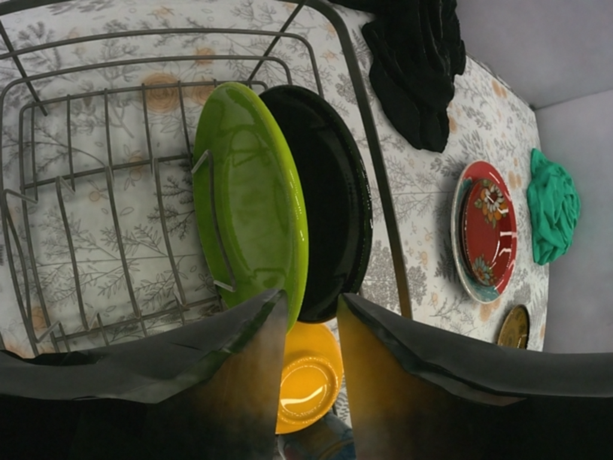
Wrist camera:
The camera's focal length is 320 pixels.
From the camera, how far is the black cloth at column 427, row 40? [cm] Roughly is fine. about 34 centimeters
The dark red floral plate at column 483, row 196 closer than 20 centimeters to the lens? no
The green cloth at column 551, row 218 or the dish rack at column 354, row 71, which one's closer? the dish rack
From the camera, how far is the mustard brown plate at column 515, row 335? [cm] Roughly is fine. about 51 centimeters
